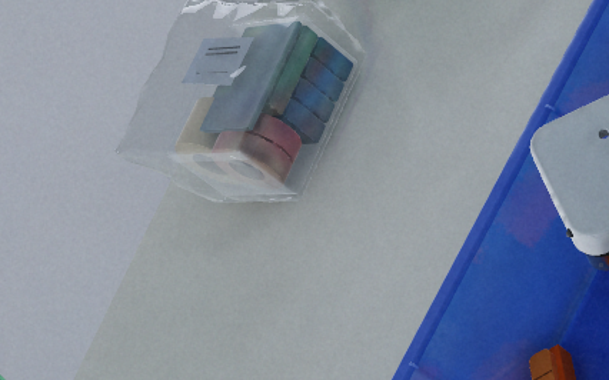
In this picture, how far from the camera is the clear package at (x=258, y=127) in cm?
Approximately 94.1 cm.
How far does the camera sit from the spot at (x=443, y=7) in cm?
Maybe 96.6 cm.
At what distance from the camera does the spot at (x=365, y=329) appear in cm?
It's about 86.5 cm away.
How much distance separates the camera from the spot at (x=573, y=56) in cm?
I'd estimate 75.5 cm.
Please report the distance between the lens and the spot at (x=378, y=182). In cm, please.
Close to 92.2 cm.
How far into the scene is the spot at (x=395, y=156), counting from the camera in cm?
Approximately 92.4 cm.
